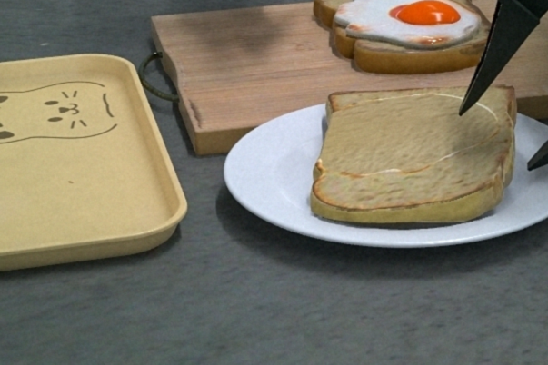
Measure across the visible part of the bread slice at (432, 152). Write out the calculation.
Physical size: about 11.0 cm
Opposite edges: (319, 152), (515, 152)
Size in the image = 515 - 319 = 196 px
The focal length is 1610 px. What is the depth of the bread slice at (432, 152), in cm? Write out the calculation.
Distance from the camera = focal length * physical size / size in the image = 1610 * 11.0 / 196 = 90.4 cm
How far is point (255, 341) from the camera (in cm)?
77.4
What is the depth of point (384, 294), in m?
0.82
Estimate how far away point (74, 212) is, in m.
0.91
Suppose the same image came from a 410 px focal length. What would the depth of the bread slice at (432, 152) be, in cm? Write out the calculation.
Distance from the camera = focal length * physical size / size in the image = 410 * 11.0 / 196 = 23.0 cm
